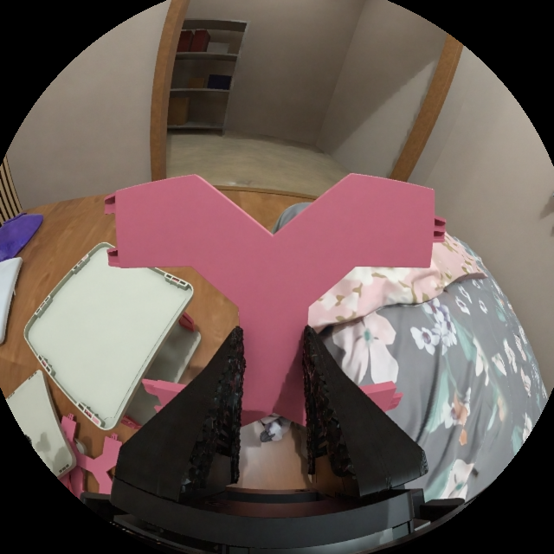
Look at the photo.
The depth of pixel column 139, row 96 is 18.8 inches.
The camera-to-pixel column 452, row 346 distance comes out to 10.8 inches.
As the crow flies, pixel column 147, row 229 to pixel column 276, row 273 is 2.5 inches.
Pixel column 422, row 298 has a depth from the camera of 12.8 inches.
